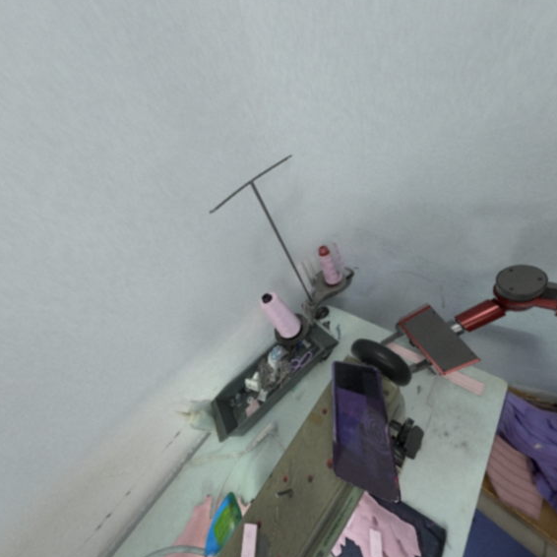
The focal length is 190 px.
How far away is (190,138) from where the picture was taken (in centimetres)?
41.6

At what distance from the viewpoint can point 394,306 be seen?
0.782 meters

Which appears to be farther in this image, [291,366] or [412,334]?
[291,366]

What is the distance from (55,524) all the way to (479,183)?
3.888ft

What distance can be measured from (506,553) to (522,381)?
612 mm

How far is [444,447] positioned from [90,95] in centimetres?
93.7

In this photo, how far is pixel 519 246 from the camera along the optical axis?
0.380 metres

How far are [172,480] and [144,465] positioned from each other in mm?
114

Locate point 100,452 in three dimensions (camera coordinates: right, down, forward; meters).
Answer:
(-0.417, 0.419, 0.450)

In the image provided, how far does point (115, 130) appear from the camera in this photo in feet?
1.145

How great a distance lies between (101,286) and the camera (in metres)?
0.383

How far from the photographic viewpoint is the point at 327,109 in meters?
0.444

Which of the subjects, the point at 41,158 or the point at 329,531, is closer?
the point at 329,531

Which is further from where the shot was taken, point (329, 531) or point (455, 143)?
point (455, 143)

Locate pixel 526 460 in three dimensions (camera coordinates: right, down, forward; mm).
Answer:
(925, 680, 595)

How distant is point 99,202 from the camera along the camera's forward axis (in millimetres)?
356

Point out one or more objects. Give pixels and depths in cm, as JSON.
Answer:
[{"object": "phone", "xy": [355, 447], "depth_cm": 24.3}, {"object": "dark grey tray", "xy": [222, 415], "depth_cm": 57.6}, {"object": "sewing machine", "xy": [299, 555], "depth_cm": 21.7}, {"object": "metal thread stand", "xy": [327, 290], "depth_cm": 69.0}]

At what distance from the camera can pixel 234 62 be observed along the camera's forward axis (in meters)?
0.412
